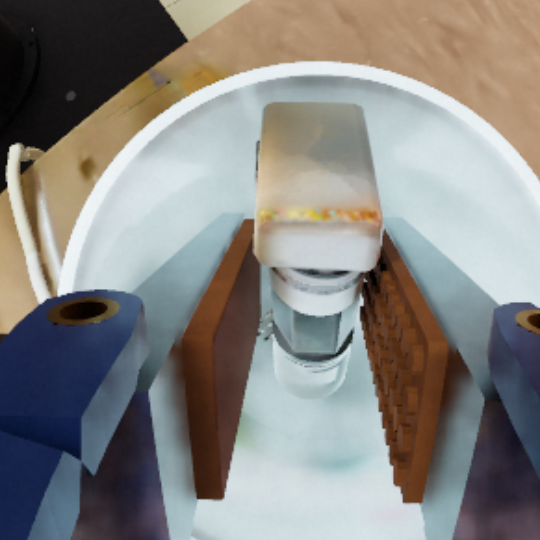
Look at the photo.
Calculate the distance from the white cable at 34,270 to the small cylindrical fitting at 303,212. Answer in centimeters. roughly 13.0 centimetres
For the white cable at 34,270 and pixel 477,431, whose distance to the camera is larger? the white cable at 34,270
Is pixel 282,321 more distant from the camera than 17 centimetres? no
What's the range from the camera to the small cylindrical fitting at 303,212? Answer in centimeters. roughly 6.8 centimetres
